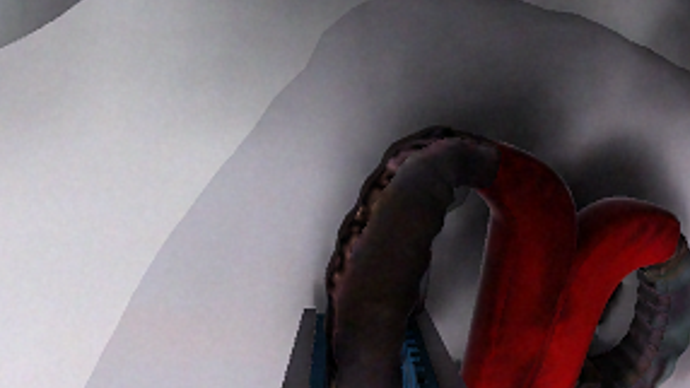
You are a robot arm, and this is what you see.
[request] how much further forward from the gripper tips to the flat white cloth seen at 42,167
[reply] 1.0 centimetres.
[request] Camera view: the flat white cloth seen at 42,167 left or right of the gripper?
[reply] Left.
